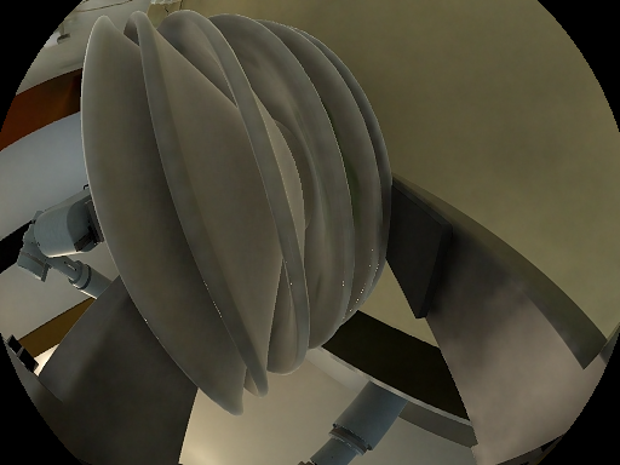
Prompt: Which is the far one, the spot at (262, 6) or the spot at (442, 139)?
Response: the spot at (262, 6)

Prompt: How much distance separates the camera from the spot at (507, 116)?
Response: 0.075 metres

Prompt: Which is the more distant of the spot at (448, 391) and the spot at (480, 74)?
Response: the spot at (448, 391)

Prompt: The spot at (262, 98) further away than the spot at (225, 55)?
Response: yes

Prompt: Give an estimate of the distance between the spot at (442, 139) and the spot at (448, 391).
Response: 0.434 metres

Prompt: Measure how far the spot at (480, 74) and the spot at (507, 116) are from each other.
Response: 0.028 metres

